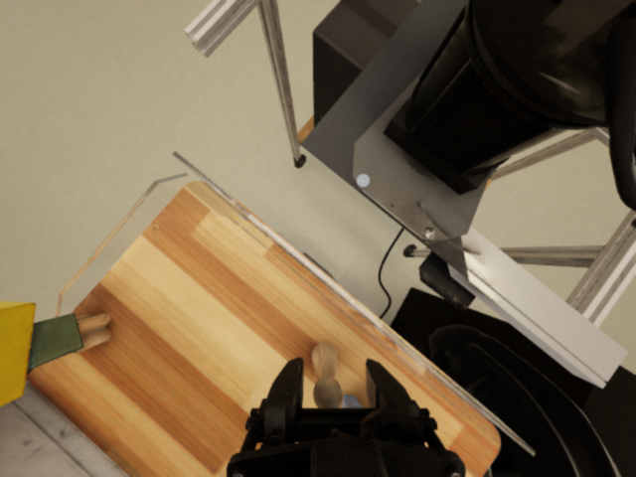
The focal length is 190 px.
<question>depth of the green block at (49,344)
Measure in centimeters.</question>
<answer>14.1 cm.</answer>
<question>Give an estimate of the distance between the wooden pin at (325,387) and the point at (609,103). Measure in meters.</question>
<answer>0.190 m.</answer>
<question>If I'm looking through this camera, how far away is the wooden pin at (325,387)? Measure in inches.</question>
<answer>5.1 in.</answer>
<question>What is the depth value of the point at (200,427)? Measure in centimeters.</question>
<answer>18.0 cm.</answer>
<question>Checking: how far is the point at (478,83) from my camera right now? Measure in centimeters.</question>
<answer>9.4 cm.</answer>
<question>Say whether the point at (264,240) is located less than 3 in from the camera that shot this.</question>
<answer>Nope.</answer>
